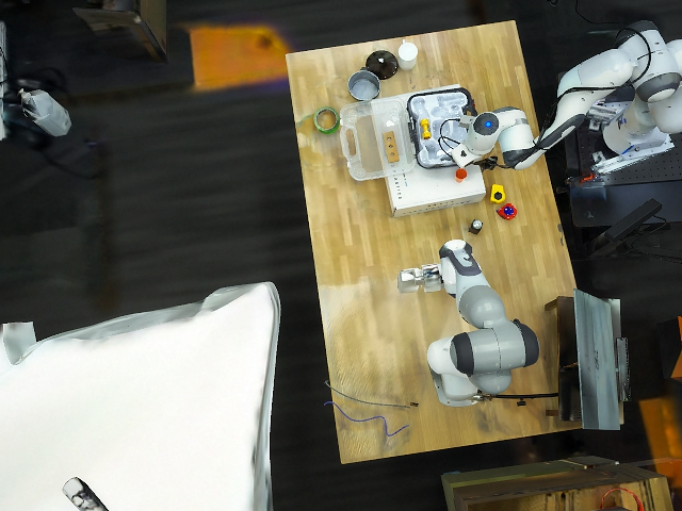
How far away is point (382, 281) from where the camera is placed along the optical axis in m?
2.417

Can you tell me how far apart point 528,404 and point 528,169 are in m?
0.854

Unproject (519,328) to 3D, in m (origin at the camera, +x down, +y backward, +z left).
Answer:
(0.182, -1.673, -0.446)

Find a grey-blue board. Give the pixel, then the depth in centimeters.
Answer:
(591, 379), 195.8 centimeters

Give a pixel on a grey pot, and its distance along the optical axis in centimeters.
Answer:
(363, 86), 258.2 centimeters

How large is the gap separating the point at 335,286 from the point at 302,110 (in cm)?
70.0

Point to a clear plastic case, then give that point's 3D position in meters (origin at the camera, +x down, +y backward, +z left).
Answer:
(371, 163), at (-0.330, -2.398, -0.109)

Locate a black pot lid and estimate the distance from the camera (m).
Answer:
(385,59), 2.591 m

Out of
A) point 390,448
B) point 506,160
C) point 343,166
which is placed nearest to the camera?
point 506,160

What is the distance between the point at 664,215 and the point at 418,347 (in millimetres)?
988

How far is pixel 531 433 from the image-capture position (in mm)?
2290

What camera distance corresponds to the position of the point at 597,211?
238.3 centimetres

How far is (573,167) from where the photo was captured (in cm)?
242.5

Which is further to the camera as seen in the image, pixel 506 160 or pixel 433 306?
pixel 433 306

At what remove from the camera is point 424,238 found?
2447 millimetres

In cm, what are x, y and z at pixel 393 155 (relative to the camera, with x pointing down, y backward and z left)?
(-35.4, -238.5, -18.8)

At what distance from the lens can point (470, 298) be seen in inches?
68.39

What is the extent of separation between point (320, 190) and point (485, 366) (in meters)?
1.083

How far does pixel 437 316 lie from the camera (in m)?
2.384

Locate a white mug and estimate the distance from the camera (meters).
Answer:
(409, 53), 2.520 meters

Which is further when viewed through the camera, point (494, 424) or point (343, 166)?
point (343, 166)

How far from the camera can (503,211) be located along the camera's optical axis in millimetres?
2436
